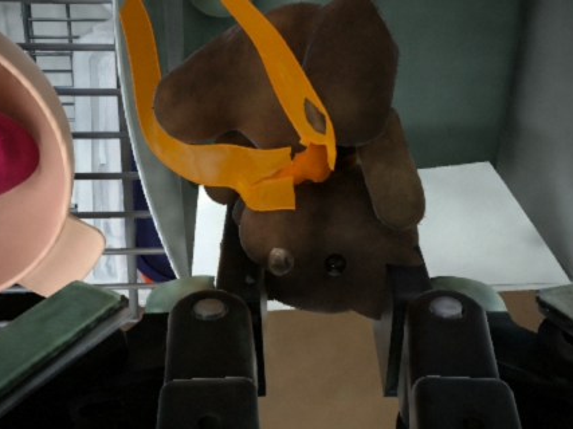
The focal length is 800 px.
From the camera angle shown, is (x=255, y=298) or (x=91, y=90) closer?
(x=255, y=298)

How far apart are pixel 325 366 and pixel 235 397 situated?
26.7 centimetres

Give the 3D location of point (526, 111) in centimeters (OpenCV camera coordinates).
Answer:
(8.3, -3.6, 27.7)

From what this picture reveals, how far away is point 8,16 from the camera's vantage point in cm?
103.7

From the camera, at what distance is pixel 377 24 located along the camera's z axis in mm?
125

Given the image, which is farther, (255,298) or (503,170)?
(503,170)

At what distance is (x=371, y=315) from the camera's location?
0.14 meters

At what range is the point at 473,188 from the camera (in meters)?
0.24

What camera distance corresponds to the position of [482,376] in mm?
105

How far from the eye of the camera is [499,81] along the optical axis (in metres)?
0.27

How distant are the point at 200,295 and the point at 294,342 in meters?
0.25

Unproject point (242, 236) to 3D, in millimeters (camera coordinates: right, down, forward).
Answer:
(-8, 4, 137)

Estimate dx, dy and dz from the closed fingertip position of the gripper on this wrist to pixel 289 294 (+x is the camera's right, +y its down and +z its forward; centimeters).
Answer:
(-0.6, 0.9, -2.2)

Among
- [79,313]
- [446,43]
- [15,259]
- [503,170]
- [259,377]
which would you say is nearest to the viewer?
[79,313]

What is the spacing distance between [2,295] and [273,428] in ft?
2.72

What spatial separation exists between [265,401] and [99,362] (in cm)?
24.4

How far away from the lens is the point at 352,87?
0.389ft

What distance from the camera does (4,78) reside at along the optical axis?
33.2 cm

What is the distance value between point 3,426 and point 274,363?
267mm

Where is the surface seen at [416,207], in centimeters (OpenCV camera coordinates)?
(2.1, -0.1, 12.8)

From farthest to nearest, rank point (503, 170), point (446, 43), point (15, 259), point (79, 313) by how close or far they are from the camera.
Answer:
point (15, 259) > point (503, 170) > point (446, 43) > point (79, 313)

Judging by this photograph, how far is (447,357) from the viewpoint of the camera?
10.8 centimetres

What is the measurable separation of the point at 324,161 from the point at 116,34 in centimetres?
8.7

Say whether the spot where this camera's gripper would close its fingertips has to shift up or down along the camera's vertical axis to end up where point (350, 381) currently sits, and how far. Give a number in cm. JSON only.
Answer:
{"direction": "down", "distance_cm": 6.7}

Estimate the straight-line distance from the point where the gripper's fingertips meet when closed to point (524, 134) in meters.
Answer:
0.14

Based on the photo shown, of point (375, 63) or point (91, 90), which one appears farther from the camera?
point (91, 90)

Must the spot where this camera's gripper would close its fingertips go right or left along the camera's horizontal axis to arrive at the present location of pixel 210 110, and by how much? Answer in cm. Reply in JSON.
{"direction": "left", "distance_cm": 2.0}
